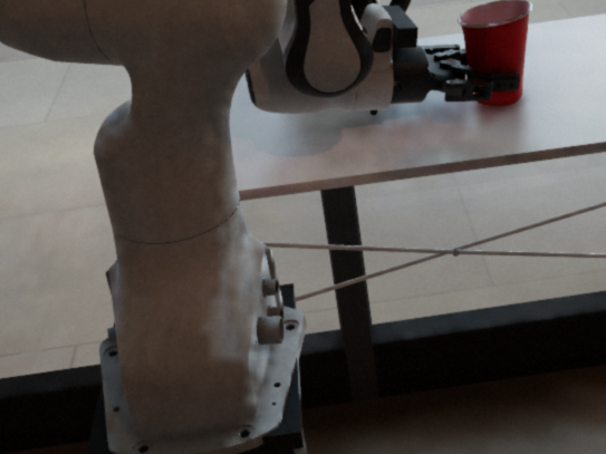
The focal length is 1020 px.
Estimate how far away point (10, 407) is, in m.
1.850
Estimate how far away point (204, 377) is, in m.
0.794
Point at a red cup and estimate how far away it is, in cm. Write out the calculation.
Pixel: (500, 47)
Endpoints: (494, 1), (494, 105)
Size in the image = 105 − 1 = 104 px
Real size ≈ 13.9 cm
Distance from the camera = focal length × real size ÷ size in the image = 1020 × 13.9 ÷ 104 = 136.3 cm
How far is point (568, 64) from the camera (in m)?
1.415
